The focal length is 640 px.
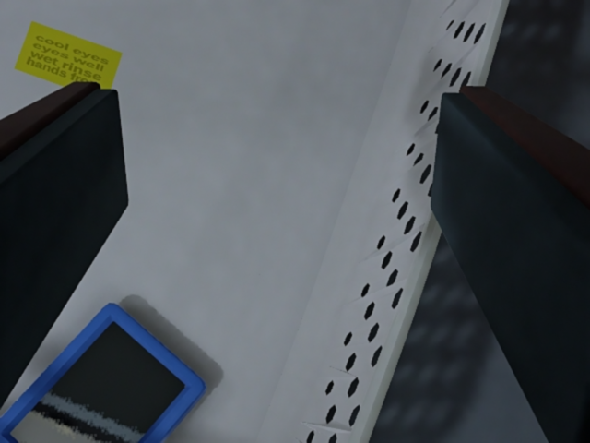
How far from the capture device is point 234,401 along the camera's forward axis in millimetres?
201

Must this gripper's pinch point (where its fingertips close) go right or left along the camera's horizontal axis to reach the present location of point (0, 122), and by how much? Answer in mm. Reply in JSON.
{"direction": "left", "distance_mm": 33}

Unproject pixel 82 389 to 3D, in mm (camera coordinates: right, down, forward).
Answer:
(-64, 51, 196)

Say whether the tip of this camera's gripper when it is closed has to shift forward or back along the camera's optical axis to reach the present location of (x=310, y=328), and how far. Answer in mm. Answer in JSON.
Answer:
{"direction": "forward", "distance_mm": 101}

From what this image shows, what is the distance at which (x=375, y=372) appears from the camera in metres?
0.134

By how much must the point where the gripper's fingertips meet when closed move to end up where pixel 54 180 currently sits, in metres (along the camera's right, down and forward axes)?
(-0.025, 0.008, -0.032)

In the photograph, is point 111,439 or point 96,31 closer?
point 111,439

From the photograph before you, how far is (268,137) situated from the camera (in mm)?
229

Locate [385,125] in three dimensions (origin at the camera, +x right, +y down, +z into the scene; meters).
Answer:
(0.032, -0.034, 0.227)

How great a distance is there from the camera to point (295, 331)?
208 millimetres

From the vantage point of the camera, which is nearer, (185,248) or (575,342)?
(575,342)

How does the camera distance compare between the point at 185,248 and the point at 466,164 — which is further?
the point at 185,248

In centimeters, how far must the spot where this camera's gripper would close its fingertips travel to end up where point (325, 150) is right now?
12.4

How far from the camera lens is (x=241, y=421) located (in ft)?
0.655

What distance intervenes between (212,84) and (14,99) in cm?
7.1

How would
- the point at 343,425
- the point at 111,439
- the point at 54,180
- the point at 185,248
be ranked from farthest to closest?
the point at 185,248 > the point at 111,439 > the point at 343,425 > the point at 54,180

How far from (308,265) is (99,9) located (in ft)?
0.415

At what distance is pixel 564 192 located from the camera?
0.060 m

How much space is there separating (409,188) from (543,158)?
4.57 inches

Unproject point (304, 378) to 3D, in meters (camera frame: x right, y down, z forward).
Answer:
(0.003, 0.048, 0.197)

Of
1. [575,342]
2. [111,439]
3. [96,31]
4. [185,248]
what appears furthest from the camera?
[96,31]

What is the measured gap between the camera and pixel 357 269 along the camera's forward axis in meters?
0.200

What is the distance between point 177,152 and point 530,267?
17.9 centimetres

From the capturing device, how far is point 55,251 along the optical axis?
7.4cm

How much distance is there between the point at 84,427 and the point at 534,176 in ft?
0.551

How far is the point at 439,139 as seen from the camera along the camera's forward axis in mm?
101

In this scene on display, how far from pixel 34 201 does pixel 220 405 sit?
0.479ft
